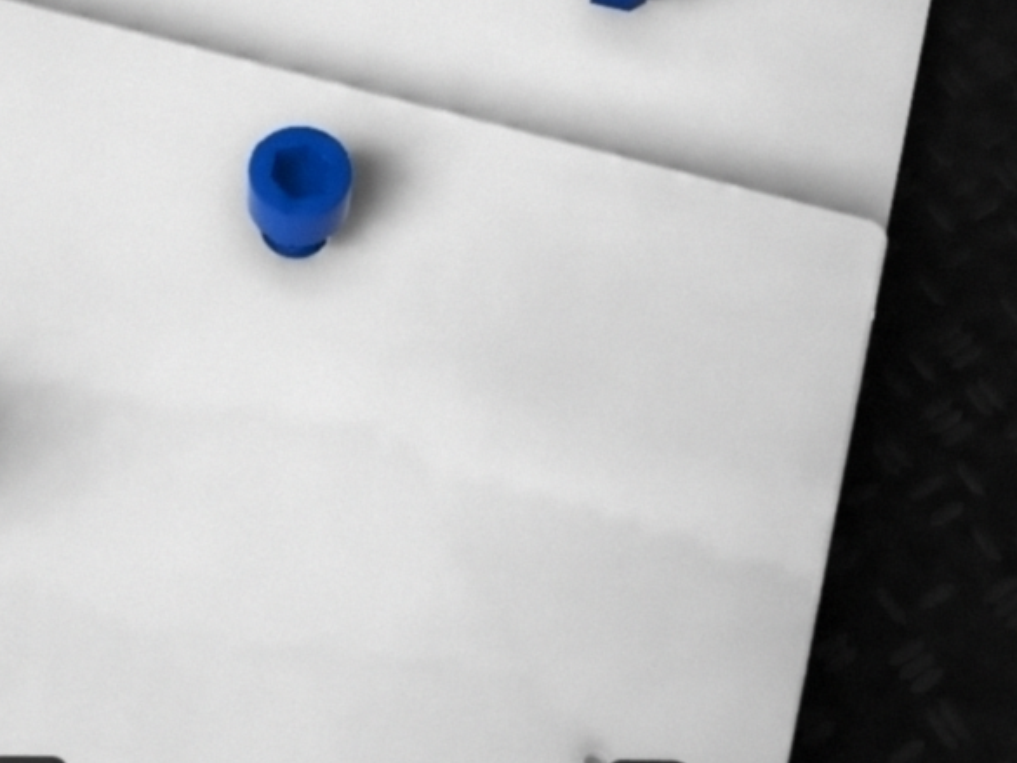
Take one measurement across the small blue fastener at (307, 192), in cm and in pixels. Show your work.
Physical size ≈ 1.3 cm
Opposite edges: (247, 192), (351, 192)
Size in the image = 351 − 247 = 104 px
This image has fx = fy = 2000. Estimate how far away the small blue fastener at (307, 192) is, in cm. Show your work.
Distance = focal length × physical size ÷ size in the image = 2000 × 1.3 ÷ 104 = 25.0 cm
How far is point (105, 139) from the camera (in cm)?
26.2
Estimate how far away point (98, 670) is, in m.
0.238
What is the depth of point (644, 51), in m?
0.285
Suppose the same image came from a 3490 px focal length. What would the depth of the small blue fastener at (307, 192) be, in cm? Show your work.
Distance = focal length × physical size ÷ size in the image = 3490 × 1.3 ÷ 104 = 43.6 cm
